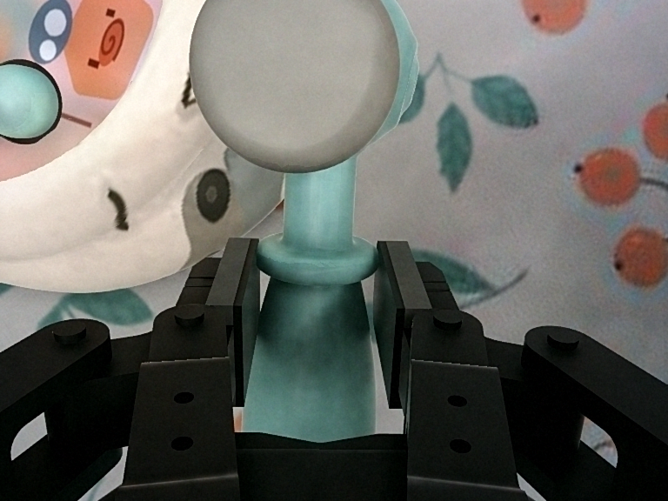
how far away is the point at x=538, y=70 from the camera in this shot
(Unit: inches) About 9.5 inches from the camera.
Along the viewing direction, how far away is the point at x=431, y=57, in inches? It's roughly 9.6 inches from the lens.
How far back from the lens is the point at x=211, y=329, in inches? Estimated at 4.4 inches.
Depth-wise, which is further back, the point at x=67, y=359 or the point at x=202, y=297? The point at x=202, y=297 is deeper.
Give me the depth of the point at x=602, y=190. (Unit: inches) 9.7 inches, roughly.
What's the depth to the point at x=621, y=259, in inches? 9.9 inches from the camera.
